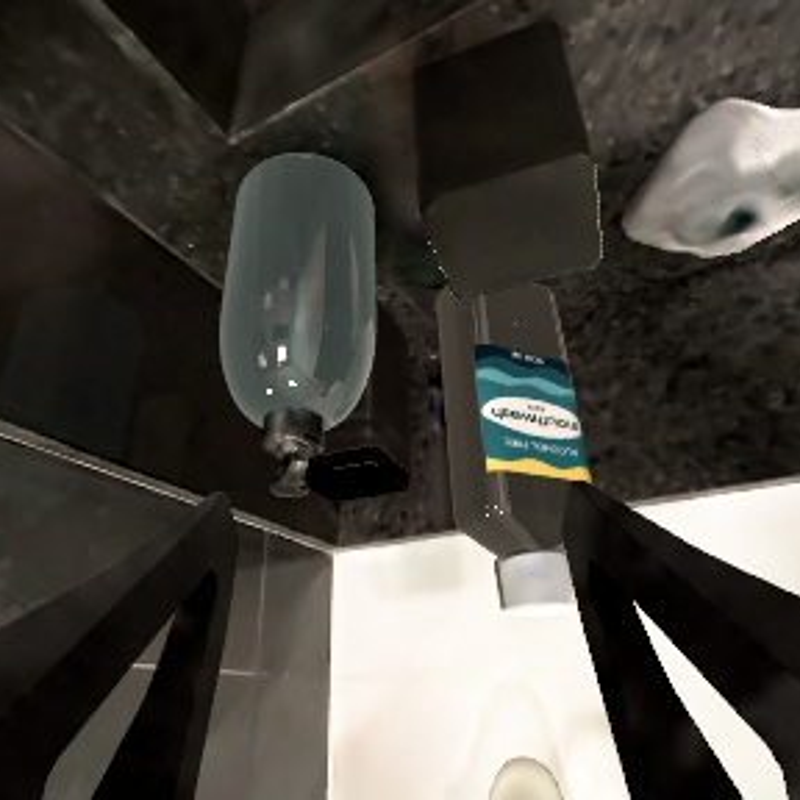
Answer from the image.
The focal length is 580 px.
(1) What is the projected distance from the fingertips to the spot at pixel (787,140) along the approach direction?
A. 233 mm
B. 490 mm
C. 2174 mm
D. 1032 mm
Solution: A.
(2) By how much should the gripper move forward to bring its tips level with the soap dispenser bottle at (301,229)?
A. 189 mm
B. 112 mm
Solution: A.
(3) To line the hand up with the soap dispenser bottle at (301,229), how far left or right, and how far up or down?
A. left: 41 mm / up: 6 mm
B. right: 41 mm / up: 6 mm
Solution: A.
